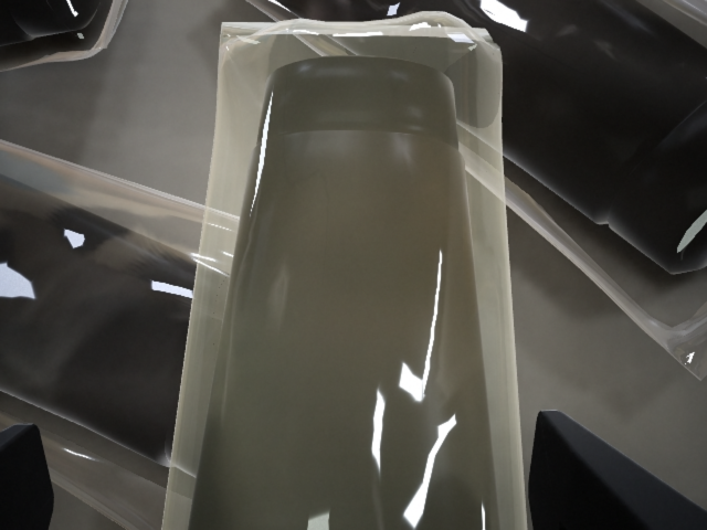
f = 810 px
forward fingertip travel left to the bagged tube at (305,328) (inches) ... 0.7
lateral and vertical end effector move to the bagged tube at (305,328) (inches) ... right by 0.1, then up by 0.4
